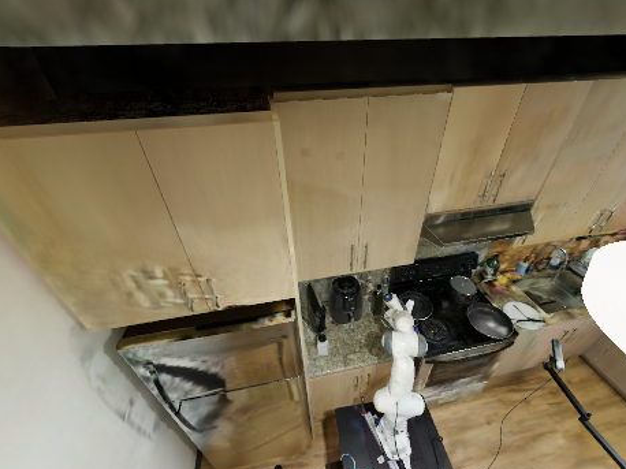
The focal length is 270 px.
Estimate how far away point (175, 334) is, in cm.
115.0
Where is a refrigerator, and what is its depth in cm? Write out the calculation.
Location: (218, 363)
Edges: (139, 376), (300, 349)
Size in pixels = sqrt((300 - 139)**2 + (376 - 349)**2) = 163 px
True size ~ 73.6 cm
Distance = focal length * true size / size in pixels = 270 * 73.6 / 163 = 121.9 cm
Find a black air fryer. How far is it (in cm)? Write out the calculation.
Location: (350, 287)
Edges: (337, 277), (348, 311)
Size in pixels = sqrt((348 - 337)**2 + (311 - 277)**2) = 36 px
True size ~ 26.4 cm
Distance = focal length * true size / size in pixels = 270 * 26.4 / 36 = 198.0 cm
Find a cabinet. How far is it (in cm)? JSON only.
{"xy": [410, 126], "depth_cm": 127.1}
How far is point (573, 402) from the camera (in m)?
1.241
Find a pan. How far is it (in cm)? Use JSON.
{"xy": [477, 317], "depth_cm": 207.4}
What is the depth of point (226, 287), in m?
1.118
